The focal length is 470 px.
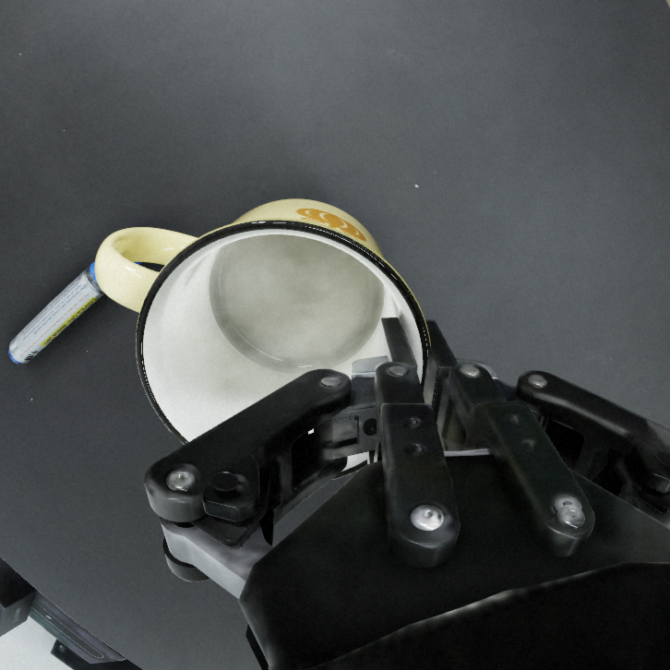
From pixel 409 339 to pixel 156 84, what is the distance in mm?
187

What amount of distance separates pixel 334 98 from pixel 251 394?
5.95 inches

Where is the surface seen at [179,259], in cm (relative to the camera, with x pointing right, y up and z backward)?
(-4.5, 2.2, -13.2)

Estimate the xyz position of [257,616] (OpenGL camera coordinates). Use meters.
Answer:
(-0.011, -0.043, -0.062)

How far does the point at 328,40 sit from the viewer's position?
0.208 metres

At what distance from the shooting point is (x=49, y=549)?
33.8 centimetres

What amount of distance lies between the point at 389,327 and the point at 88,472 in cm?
26.7

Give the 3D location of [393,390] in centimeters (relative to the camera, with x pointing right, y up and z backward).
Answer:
(1.4, -1.4, -11.5)

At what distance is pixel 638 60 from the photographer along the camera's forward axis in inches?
8.21

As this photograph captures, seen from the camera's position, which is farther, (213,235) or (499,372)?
(499,372)

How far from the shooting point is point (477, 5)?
20.0 cm

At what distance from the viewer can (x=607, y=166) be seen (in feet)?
0.767

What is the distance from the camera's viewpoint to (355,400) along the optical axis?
122mm

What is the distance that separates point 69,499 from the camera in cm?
31.4

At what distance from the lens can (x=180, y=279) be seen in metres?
0.143

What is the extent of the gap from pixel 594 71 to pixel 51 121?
31.1cm

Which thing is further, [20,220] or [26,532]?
[26,532]

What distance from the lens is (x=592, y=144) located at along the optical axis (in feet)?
0.751

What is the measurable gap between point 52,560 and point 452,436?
1.319 ft

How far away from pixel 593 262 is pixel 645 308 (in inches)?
2.26

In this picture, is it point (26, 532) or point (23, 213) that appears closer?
point (23, 213)

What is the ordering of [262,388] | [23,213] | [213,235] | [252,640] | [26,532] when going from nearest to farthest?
1. [252,640]
2. [213,235]
3. [262,388]
4. [23,213]
5. [26,532]

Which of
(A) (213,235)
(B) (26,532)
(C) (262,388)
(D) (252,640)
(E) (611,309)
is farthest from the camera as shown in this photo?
(B) (26,532)
